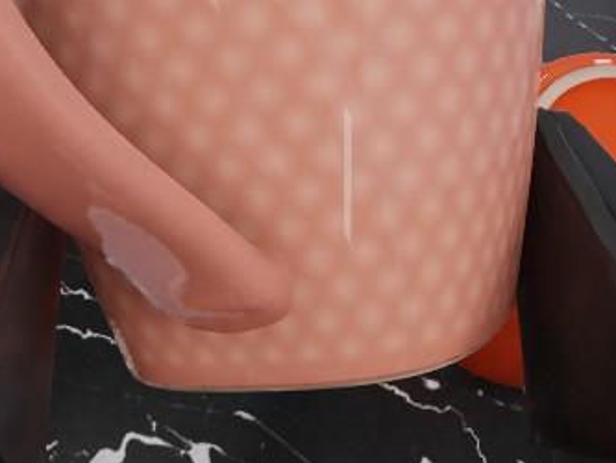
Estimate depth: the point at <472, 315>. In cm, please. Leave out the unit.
14
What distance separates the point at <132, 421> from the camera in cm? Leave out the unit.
37
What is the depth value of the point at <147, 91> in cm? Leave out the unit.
13
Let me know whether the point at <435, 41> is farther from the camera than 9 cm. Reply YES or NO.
YES
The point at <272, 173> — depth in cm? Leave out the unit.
13
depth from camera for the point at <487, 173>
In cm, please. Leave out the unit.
14
